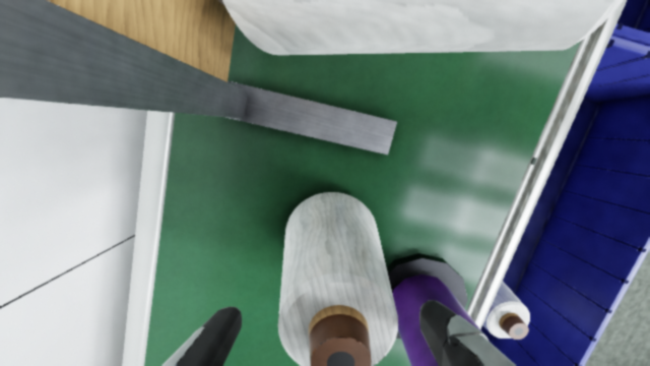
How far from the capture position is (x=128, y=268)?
1.163 feet

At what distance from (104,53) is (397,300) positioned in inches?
9.18

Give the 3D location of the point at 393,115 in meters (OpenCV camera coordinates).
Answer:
(0.055, -0.054, 0.208)

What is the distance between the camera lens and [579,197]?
38.3cm

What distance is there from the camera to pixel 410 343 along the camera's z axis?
0.596 ft

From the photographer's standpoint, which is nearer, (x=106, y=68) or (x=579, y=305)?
(x=106, y=68)

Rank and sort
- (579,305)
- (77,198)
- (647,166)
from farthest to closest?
1. (579,305)
2. (647,166)
3. (77,198)

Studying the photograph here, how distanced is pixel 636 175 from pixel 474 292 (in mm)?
284

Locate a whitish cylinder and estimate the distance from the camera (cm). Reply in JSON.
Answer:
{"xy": [336, 231], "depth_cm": 14.9}

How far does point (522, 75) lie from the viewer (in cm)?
20.2

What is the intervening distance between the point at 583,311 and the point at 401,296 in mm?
318

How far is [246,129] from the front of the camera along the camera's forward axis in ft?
0.688

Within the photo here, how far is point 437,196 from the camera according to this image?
0.223m

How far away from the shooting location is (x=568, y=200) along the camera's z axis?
0.398m

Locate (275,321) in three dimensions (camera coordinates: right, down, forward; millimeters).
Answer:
(-47, 133, 249)

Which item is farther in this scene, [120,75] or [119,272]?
[119,272]

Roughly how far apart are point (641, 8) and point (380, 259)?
0.540 meters

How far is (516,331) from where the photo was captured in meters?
0.315
